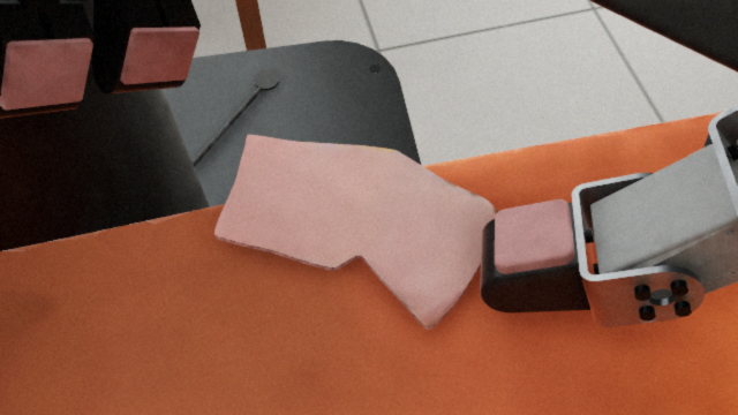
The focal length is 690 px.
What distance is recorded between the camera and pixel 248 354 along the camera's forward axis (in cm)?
19.8

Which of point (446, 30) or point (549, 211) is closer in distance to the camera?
point (549, 211)

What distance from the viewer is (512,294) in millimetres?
183

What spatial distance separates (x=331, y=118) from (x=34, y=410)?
56.7cm

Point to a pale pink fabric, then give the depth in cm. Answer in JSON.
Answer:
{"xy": [409, 217], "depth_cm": 21.7}

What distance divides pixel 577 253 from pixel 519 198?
2.05 inches

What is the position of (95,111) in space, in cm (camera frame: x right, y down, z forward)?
(-10.7, -3.8, 26.9)

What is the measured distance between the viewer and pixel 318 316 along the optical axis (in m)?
0.204

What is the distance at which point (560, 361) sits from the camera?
0.197 metres

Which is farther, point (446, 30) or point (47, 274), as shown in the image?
point (446, 30)

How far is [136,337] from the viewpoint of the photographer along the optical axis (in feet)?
0.661

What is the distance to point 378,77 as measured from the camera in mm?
763

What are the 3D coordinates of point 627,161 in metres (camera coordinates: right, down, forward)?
(0.088, -0.015, 0.232)

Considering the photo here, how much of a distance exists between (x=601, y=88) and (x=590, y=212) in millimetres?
1165

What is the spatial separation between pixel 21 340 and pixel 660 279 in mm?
177

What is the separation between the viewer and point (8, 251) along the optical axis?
217 mm

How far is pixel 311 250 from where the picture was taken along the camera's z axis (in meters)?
0.211
